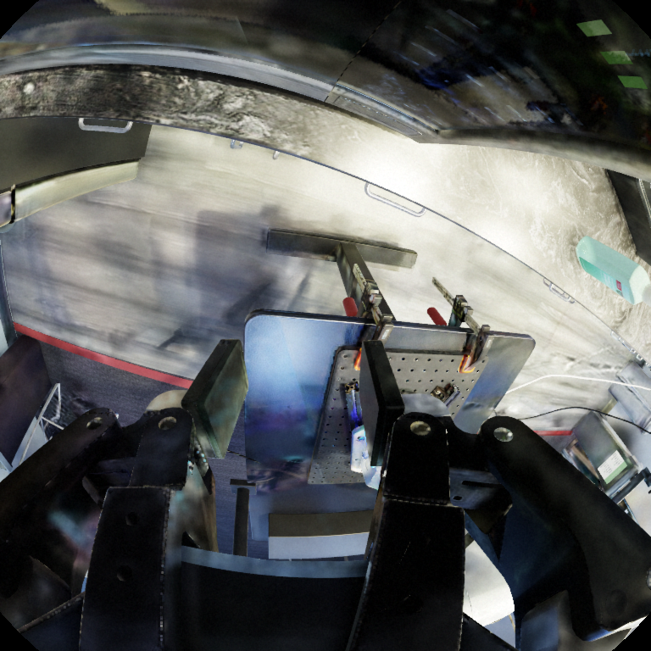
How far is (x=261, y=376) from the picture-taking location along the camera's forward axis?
1.626 feet

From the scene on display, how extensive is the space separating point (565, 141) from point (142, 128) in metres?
1.16

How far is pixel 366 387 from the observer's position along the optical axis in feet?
0.28

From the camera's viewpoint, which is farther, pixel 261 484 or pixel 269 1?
pixel 261 484

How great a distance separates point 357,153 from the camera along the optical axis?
0.892ft

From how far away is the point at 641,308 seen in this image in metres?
0.46

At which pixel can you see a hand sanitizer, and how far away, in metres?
(625, 284), 0.261 metres

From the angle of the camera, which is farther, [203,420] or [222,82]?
[222,82]

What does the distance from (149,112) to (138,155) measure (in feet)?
2.81

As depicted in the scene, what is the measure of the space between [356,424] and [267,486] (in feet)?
1.25

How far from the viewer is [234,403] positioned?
0.09 m

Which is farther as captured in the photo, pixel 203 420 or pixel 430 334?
pixel 430 334

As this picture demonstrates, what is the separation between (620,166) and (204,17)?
198mm

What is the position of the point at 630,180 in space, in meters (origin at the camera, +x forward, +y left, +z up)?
(0.236, -0.450, 0.215)

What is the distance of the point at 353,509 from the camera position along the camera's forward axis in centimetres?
89.3

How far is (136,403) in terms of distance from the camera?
1531 millimetres

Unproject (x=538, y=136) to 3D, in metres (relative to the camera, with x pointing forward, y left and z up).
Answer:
(0.095, -0.100, 0.089)

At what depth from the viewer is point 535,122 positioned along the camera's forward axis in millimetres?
88
